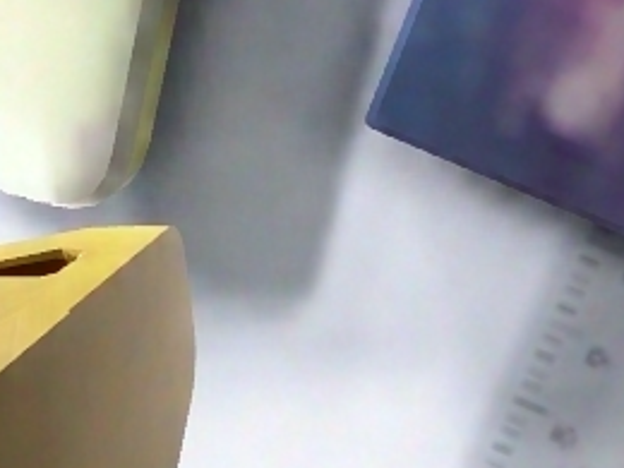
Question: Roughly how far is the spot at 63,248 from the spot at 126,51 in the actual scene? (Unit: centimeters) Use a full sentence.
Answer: A string stretched from the spot at 63,248 to the spot at 126,51 would measure 4.1 cm.

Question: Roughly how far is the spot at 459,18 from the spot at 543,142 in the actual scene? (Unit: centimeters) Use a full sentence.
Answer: A string stretched from the spot at 459,18 to the spot at 543,142 would measure 1.5 cm.

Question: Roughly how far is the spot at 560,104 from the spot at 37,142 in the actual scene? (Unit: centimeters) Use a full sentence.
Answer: A string stretched from the spot at 560,104 to the spot at 37,142 would measure 5.1 cm.

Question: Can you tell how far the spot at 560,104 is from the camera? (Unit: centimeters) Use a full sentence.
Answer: The range from the camera to the spot at 560,104 is 10.7 cm.

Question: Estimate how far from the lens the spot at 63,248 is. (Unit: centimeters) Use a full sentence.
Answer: The range from the camera to the spot at 63,248 is 7.4 cm.

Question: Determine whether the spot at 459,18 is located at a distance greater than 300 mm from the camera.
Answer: no

